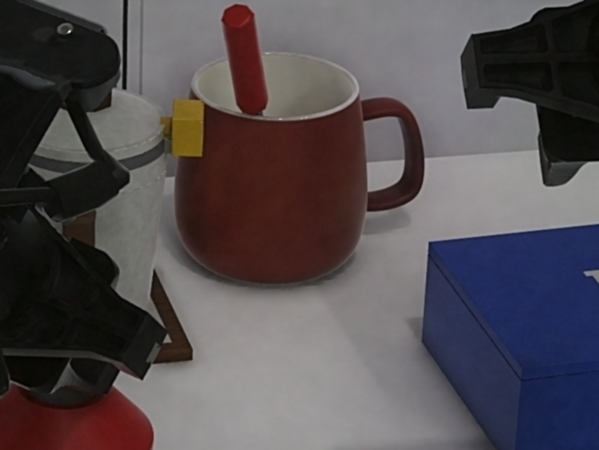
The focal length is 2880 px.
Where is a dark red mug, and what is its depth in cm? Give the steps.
Position in the image: (307, 196)
Opposite edges: (279, 284), (320, 58)
Size in pixels = √((320 - 279)² + (284 - 58)²) = 230 px
Physical size ≈ 11.4 cm
Distance = focal length × physical size / size in pixels = 2880 × 11.4 / 230 = 142.7 cm
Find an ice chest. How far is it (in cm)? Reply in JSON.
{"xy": [552, 349], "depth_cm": 121.6}
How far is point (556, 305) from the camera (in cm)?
125.0
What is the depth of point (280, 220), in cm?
133.8
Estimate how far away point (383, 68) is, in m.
1.467
